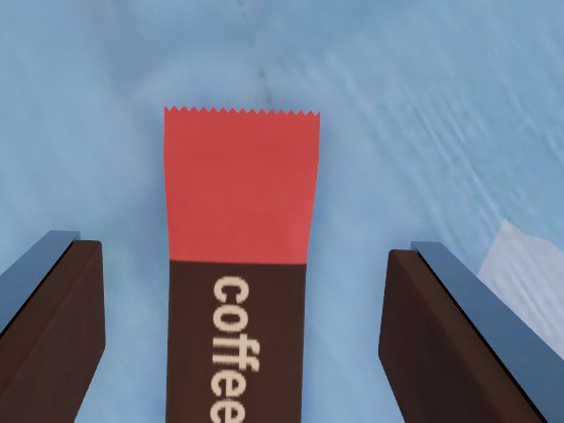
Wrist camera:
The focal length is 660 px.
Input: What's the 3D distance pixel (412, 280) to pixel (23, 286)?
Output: 1.6 inches
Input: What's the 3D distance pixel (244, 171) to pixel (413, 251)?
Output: 1.0 inches
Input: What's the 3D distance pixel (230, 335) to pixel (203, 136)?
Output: 1.1 inches
